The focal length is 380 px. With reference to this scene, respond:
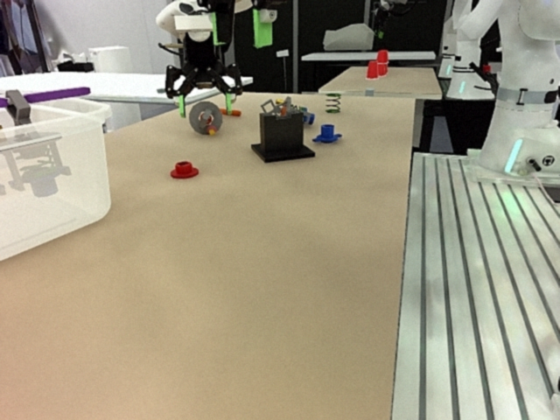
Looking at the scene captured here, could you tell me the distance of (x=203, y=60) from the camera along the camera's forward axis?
2.460 ft

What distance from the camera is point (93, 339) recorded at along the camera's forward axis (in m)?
0.259

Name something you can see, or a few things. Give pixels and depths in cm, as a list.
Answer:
- red flanged disc [179,173]: 53.6 cm
- blue flanged collar [325,136]: 67.4 cm
- jig [285,146]: 61.6 cm

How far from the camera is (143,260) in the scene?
1.136ft

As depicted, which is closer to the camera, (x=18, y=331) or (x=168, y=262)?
(x=18, y=331)

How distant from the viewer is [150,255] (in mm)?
354

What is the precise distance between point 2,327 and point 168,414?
15.3 cm

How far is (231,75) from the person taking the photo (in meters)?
0.773

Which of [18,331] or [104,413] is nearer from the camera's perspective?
[104,413]

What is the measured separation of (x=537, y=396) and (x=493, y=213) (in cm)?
41.6

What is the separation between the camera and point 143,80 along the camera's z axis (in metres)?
1.738

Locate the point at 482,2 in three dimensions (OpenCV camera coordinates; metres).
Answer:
(0.930, -0.954, 1.743)

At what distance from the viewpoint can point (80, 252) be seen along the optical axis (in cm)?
36.0

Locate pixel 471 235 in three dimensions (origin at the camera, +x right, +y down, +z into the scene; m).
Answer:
(0.322, 0.043, 0.640)

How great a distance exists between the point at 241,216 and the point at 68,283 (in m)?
0.179

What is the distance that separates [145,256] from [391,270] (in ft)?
0.727

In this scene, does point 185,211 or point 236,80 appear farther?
point 236,80

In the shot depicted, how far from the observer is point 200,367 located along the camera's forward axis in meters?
0.236
